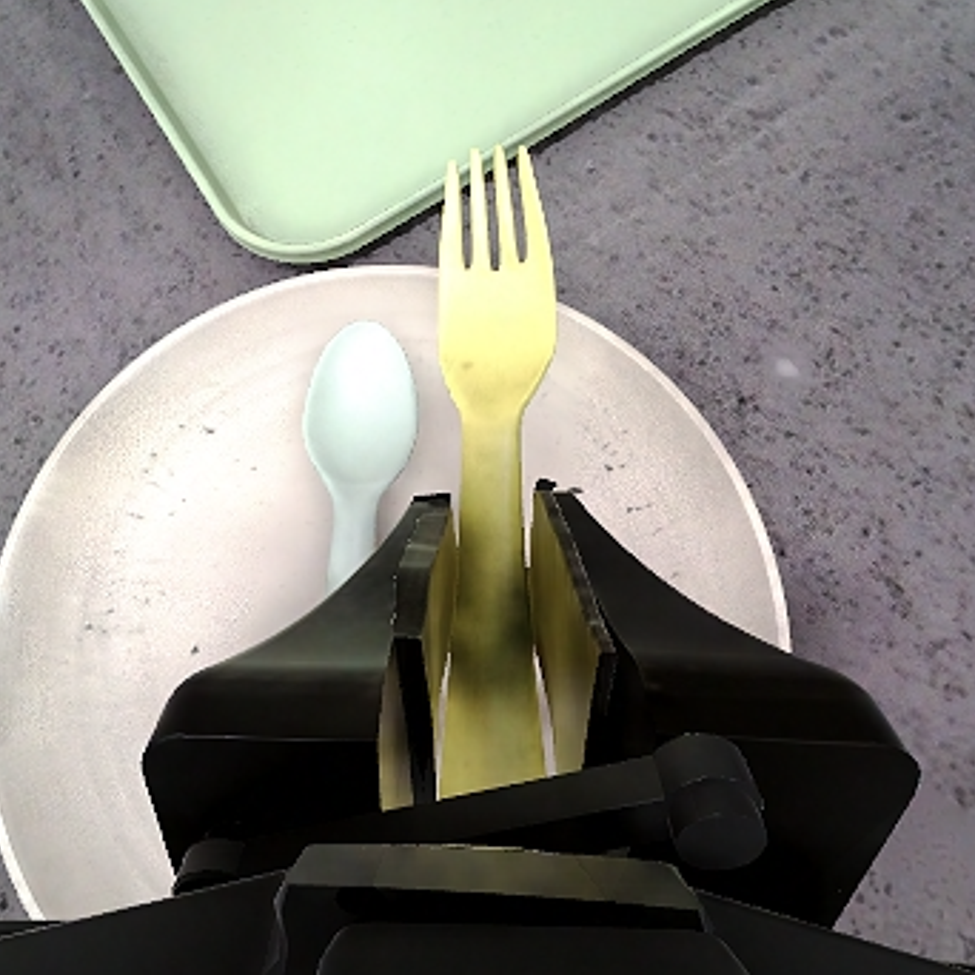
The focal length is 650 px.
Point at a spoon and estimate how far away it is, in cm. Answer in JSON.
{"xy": [340, 403], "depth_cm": 19.4}
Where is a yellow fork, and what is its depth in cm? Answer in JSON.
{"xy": [497, 677], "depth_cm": 11.9}
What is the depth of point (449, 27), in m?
0.240
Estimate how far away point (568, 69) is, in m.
0.231
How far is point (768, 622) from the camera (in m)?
0.154
